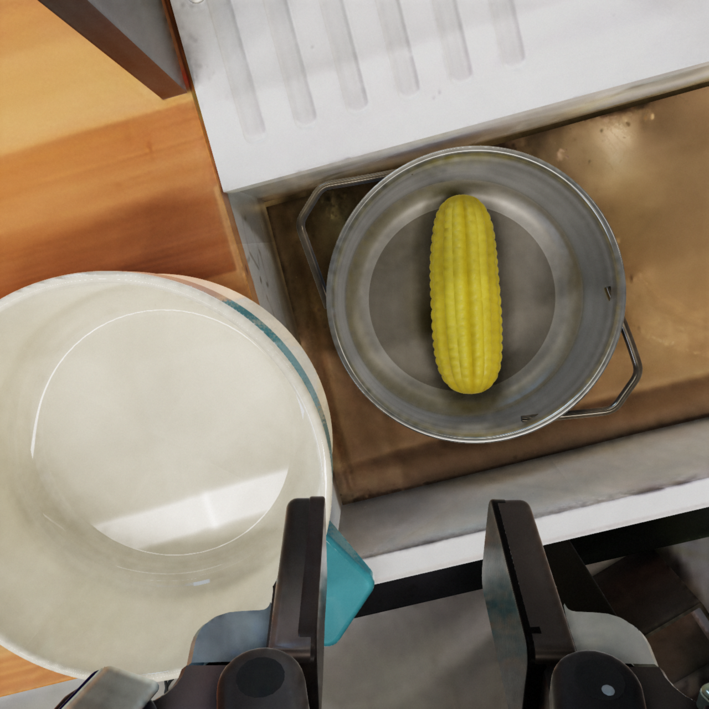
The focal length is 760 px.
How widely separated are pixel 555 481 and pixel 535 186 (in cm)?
12.9

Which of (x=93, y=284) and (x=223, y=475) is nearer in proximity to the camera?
(x=93, y=284)

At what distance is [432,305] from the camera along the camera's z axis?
0.35 m

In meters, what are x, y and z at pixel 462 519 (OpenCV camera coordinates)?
(0.045, 0.068, 0.312)

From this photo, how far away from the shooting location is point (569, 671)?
0.10 m

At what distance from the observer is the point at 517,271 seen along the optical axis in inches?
14.31

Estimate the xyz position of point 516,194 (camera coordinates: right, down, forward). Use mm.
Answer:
(76, -75, 356)

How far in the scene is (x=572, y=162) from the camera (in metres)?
0.35

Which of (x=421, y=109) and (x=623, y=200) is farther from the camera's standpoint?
(x=623, y=200)

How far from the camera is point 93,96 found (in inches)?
10.28

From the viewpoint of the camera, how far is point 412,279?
367 mm

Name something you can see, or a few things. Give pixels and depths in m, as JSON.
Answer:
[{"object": "yellow corn", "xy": [463, 223], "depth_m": 0.337}]

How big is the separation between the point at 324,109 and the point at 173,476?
0.14 metres

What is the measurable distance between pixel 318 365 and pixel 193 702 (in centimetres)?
26.3

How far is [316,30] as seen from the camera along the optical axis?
256mm

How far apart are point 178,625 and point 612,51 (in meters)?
0.24

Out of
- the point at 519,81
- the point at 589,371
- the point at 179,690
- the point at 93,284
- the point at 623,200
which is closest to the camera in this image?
the point at 179,690

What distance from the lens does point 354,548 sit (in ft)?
1.02
